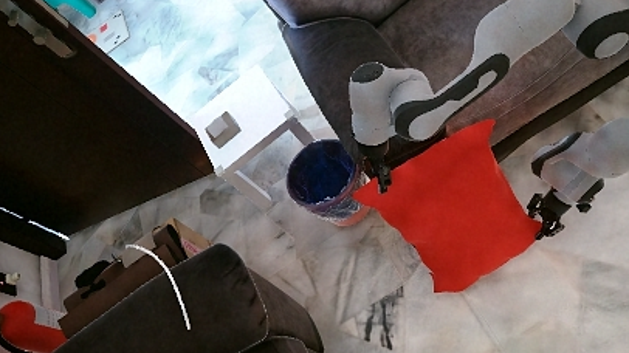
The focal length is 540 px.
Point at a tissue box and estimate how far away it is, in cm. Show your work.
Position in the image: (219, 140)
Endpoints: (210, 139), (235, 119)
Size in the image = √((235 − 210)² + (139 − 119)²) = 32 px
Actual size ≈ 11.5 cm
Depth = focal length × actual size ÷ size in the image = 540 × 11.5 ÷ 32 = 194.1 cm
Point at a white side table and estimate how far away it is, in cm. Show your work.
Position in the image: (242, 99)
Endpoints: (215, 173), (294, 108)
Size in the image = √((294 − 215)² + (173 − 108)²) = 102 px
Actual size ≈ 36.7 cm
Depth = focal length × actual size ÷ size in the image = 540 × 36.7 ÷ 102 = 194.3 cm
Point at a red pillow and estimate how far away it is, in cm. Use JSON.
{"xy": [440, 211], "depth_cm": 141.3}
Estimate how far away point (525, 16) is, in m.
1.051
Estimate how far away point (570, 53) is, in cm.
150.1
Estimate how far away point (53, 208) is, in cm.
243.0
